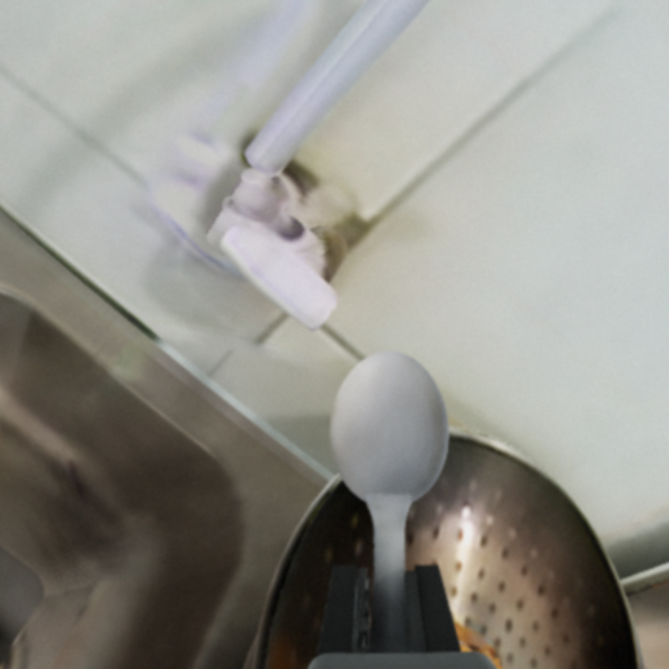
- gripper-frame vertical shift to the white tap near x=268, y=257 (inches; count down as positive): -4
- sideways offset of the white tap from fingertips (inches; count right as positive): -2
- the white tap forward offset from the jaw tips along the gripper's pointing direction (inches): 6
